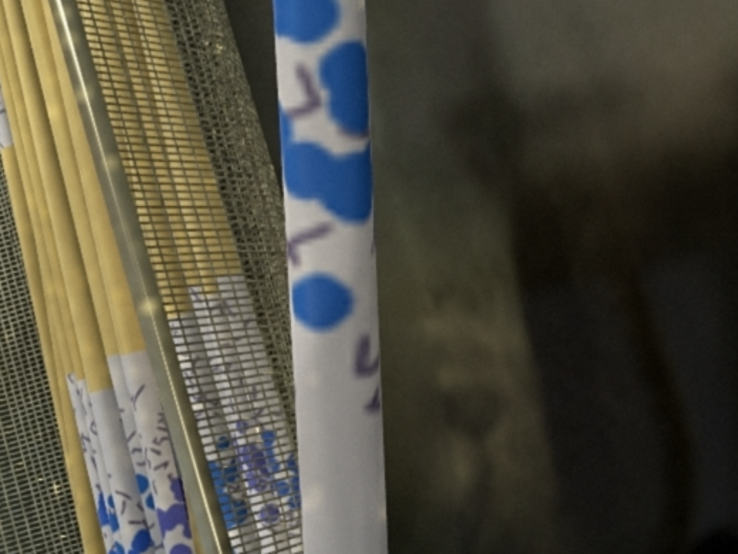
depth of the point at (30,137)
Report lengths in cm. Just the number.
43
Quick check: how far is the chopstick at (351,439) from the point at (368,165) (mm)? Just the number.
22
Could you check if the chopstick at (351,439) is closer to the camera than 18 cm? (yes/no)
Yes.
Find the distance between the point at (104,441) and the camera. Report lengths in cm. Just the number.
42
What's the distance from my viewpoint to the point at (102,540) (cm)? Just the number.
44
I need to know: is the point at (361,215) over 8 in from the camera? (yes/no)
No.
